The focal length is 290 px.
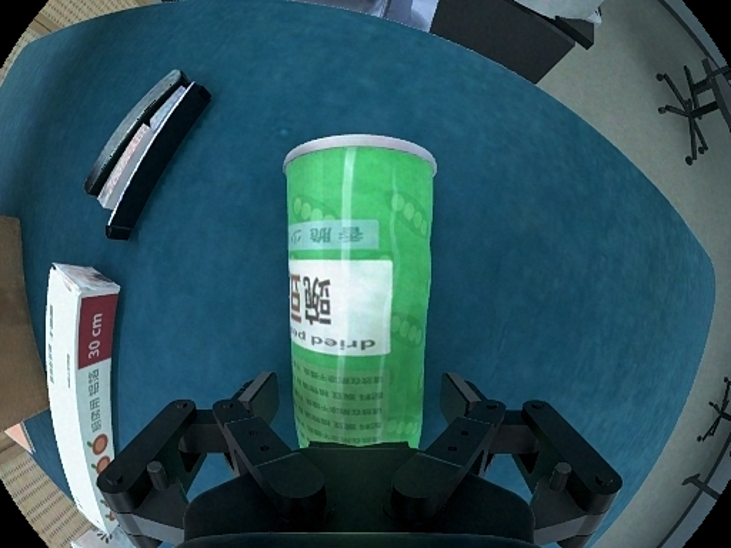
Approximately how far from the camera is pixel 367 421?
0.103m

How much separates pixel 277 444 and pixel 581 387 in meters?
0.227

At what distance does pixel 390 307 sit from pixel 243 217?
0.370 feet

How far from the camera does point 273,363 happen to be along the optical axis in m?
0.167

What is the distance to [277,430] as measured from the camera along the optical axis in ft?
0.553

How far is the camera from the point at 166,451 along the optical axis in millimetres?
61

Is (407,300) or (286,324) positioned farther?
(286,324)

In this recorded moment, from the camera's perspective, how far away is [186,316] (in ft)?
0.540

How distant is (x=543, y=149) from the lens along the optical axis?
16.4cm

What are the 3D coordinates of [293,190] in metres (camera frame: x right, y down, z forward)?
(-0.028, -0.033, 0.108)

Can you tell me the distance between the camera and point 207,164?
0.161 m

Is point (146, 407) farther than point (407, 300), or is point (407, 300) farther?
point (146, 407)

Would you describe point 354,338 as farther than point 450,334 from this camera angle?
No

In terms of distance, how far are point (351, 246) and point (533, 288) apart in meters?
0.136

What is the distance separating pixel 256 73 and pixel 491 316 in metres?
0.229

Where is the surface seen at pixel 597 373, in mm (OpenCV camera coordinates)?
(189, 81, 172)

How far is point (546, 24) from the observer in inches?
6.34
